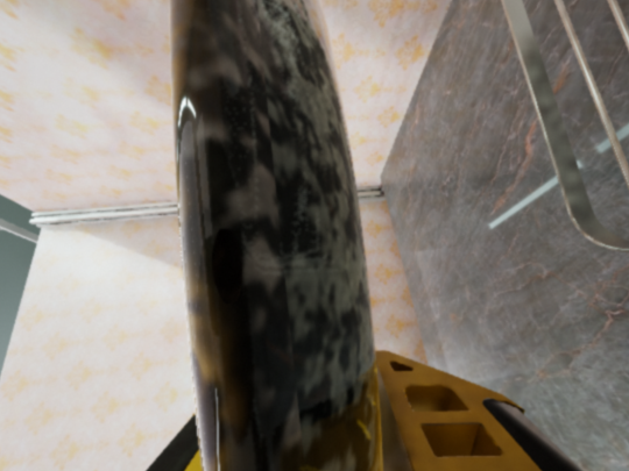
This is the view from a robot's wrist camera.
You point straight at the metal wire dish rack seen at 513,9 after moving 4 inches right and 6 inches up.
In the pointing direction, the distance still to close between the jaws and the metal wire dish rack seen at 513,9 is 6 inches.
